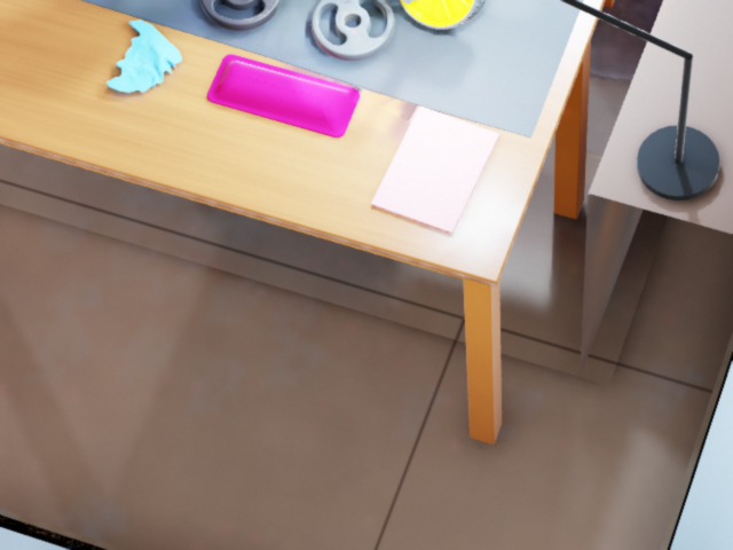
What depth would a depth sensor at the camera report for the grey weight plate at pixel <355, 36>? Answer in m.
4.61 meters

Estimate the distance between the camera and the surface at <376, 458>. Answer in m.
5.07 meters

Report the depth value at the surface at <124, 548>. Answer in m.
5.01 meters

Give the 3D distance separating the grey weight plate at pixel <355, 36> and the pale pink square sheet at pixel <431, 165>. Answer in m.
0.29 meters

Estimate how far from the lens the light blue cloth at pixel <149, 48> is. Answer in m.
4.64 meters

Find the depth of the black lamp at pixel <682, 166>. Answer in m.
4.48 meters

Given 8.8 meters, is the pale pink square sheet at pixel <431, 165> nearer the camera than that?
yes

